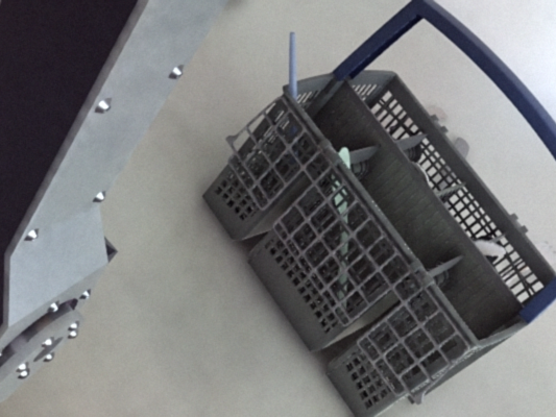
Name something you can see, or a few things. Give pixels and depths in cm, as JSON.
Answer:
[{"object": "blue stick", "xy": [291, 89], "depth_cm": 59.7}, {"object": "gray cutlery basket", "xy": [401, 286], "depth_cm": 57.4}]

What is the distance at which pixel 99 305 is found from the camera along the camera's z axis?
1.813ft

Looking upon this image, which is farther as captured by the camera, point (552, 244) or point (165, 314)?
point (552, 244)

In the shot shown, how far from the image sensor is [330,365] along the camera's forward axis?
24.56 inches

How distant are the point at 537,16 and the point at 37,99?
969mm

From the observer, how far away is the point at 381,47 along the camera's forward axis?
63.8cm

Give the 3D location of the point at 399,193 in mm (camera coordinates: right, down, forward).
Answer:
(88, -11, 643)

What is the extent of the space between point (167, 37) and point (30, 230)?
8.4 centimetres

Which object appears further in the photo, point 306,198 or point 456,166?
point 456,166

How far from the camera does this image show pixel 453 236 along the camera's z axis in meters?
0.622

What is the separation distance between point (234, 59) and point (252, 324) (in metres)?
0.296

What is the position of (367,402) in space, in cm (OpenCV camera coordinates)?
(6.4, 14.0, 63.7)

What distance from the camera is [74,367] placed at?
51.4 centimetres

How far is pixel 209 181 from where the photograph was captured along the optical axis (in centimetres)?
68.8

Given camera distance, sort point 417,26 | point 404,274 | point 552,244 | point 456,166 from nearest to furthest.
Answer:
point 404,274, point 456,166, point 552,244, point 417,26

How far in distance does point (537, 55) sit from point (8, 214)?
96.6 cm

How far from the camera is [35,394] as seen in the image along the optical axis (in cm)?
48.9

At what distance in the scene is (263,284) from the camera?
649 millimetres
